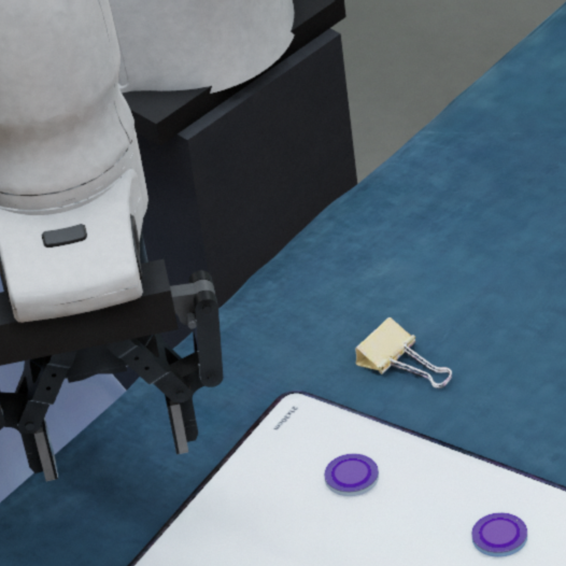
Query: The purple magnet at (x=506, y=539) — depth?
(A) 3.9 meters
(B) 1.8 meters
Result: B
Query: Tell me the distance from the camera to the yellow binder clip at (x=375, y=354).
(A) 1.9 meters
(B) 0.8 meters
(C) 1.2 meters
Result: A
